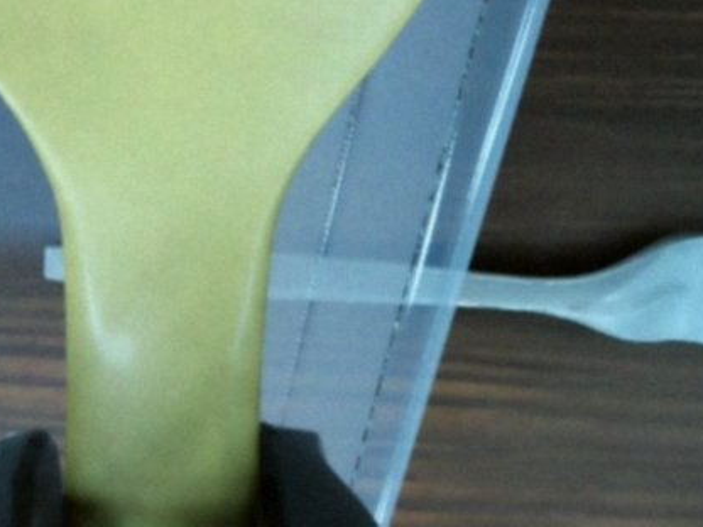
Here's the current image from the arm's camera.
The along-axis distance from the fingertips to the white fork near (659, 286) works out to 13.1 centimetres.
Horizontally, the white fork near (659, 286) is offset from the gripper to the right.
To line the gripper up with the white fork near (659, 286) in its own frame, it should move 10.2 centimetres right and 7.8 centimetres down.
